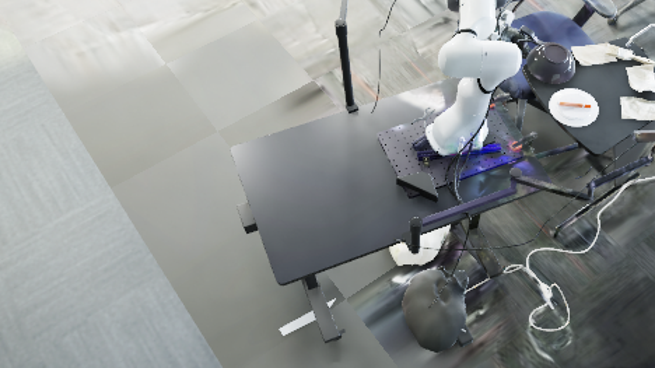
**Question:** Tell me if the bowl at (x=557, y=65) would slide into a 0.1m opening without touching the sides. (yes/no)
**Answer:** No

